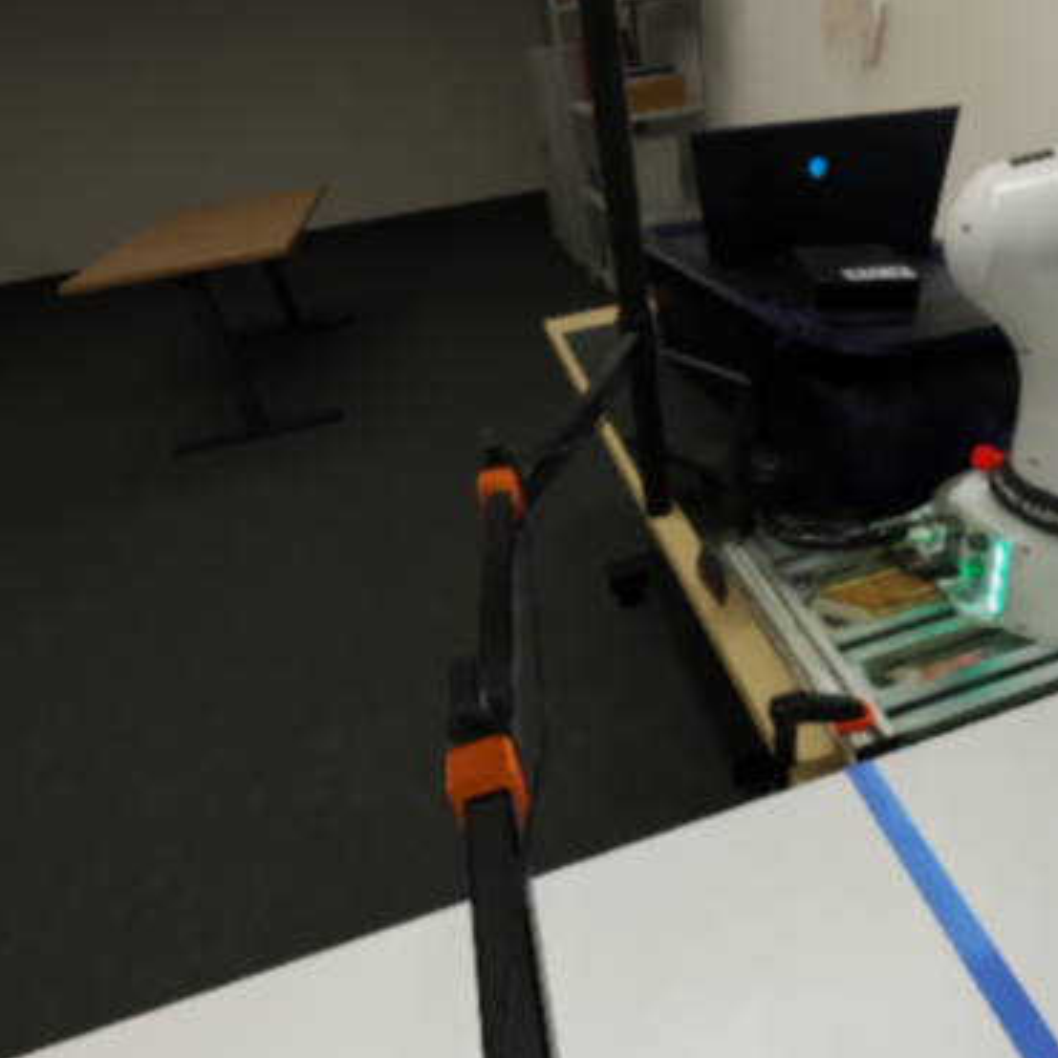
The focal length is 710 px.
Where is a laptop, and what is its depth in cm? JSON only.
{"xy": [798, 164], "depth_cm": 87.2}
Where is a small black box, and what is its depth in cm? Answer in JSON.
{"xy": [858, 273], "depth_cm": 78.9}
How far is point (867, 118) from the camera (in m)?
0.81
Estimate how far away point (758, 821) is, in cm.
51.3
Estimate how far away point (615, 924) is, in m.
0.47
